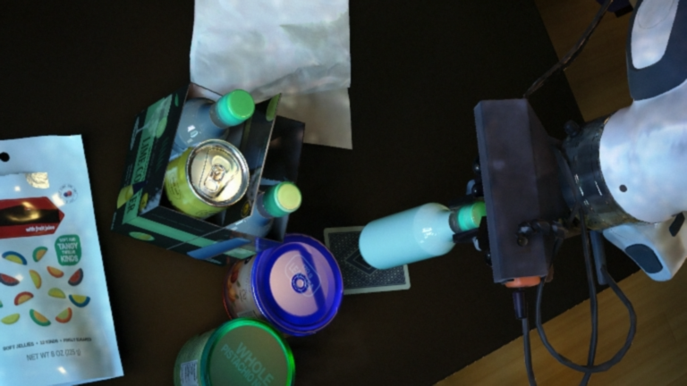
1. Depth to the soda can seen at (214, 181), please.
Approximately 1.10 m
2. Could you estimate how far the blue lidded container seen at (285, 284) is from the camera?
Approximately 1.21 m
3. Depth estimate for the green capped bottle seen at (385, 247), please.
Approximately 1.29 m
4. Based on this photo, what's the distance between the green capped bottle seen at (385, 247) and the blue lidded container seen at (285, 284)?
Approximately 0.12 m
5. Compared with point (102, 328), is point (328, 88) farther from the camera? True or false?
True
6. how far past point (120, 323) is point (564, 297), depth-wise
Approximately 0.26 m
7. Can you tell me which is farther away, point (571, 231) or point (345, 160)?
Point (345, 160)
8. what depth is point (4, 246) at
Approximately 1.14 m
